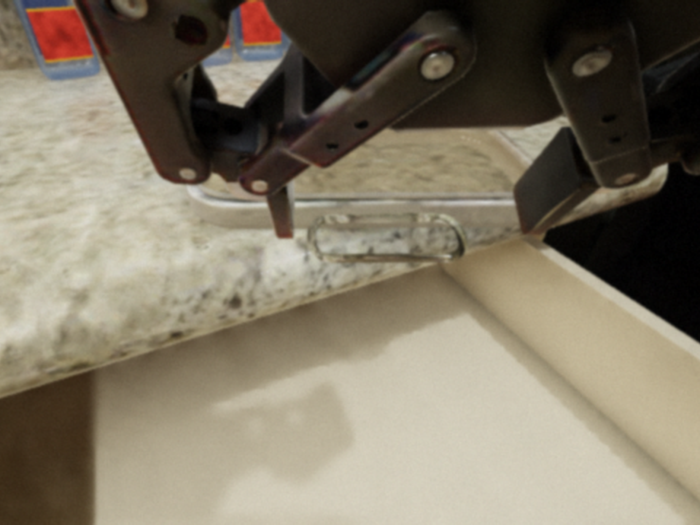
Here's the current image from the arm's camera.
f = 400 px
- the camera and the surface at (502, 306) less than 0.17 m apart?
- No
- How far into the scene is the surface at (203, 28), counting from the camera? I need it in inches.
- That's 2.4 in.
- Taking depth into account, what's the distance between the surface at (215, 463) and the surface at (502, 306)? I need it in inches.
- Straight line: 9.6 in.
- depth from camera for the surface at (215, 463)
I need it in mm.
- The camera is 230 mm from the surface at (215, 463).
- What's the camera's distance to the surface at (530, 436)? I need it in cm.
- The depth is 26.3 cm.
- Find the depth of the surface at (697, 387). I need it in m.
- The camera is 0.227 m from the surface at (697, 387).
